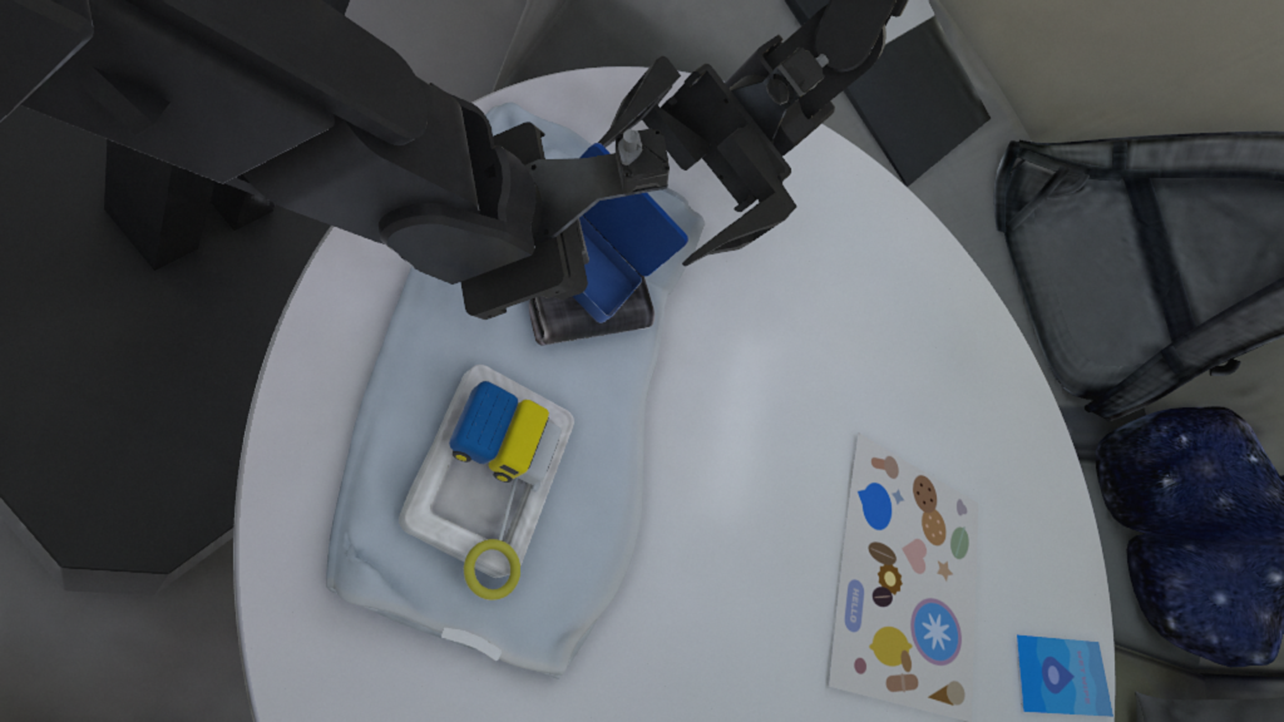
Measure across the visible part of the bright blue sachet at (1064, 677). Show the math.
Real span ≈ 6.7 cm
Edges: (1063, 714), (1067, 639)
Span in pixels = √((1067 − 1063)² + (714 − 639)²) = 75 px
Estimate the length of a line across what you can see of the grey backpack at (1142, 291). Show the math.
Real span ≈ 41.6 cm
Edges: (1137, 136), (1147, 405)
Span in pixels = √((1147 − 1137)² + (405 − 136)²) = 269 px
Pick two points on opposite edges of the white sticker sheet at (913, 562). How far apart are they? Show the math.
Real span ≈ 19.8 cm
Edges: (899, 704), (923, 471)
Span in pixels = √((923 − 899)² + (704 − 471)²) = 234 px
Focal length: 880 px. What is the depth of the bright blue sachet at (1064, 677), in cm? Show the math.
Distance from the camera = focal length × real span / span in pixels = 880 × 6.7 / 75 = 78.6 cm
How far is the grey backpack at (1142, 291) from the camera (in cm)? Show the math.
Distance from the camera = focal length × real span / span in pixels = 880 × 41.6 / 269 = 136.1 cm
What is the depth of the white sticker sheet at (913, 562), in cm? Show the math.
Distance from the camera = focal length × real span / span in pixels = 880 × 19.8 / 234 = 74.5 cm
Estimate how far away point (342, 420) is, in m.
0.532
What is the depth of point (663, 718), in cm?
57.9
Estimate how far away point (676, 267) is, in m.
0.686
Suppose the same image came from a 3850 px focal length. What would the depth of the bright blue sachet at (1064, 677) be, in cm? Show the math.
Distance from the camera = focal length × real span / span in pixels = 3850 × 6.7 / 75 = 343.9 cm
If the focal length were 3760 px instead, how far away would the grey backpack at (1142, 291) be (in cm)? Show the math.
Distance from the camera = focal length × real span / span in pixels = 3760 × 41.6 / 269 = 581.5 cm
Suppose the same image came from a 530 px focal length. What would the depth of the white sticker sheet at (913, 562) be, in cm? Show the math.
Distance from the camera = focal length × real span / span in pixels = 530 × 19.8 / 234 = 44.8 cm
